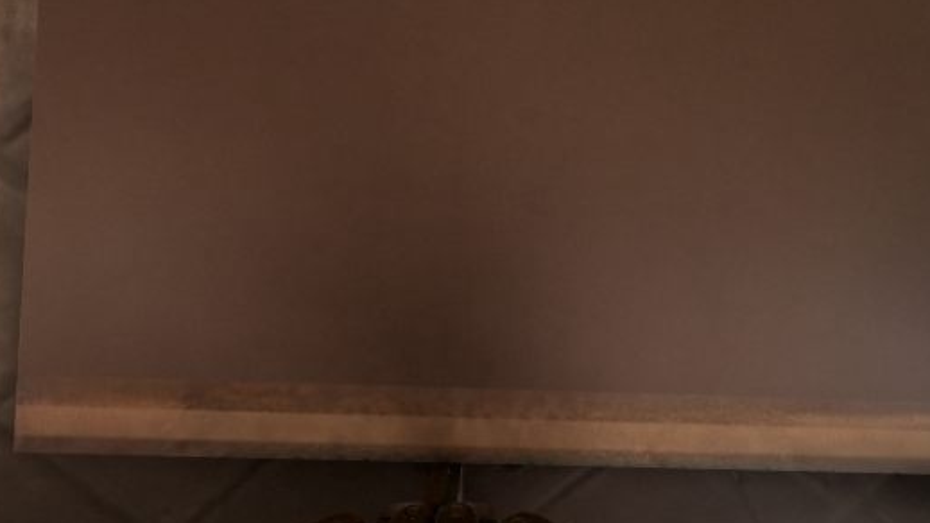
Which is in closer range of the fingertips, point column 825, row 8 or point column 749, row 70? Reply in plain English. It's point column 749, row 70 that's closer.
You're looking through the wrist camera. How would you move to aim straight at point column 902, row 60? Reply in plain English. You'd go 18.7 centimetres right and 17.4 centimetres up.
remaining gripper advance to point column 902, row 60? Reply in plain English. I'd say 0.7 centimetres.
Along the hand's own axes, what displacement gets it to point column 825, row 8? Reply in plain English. In the gripper's own frame, the offset from the fingertips to point column 825, row 8 is 15.5 centimetres right, 19.5 centimetres up and 0.8 centimetres forward.
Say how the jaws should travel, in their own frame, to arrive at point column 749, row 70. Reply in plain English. The gripper should go 12.3 centimetres right, 16.8 centimetres up and 0.6 centimetres forward.
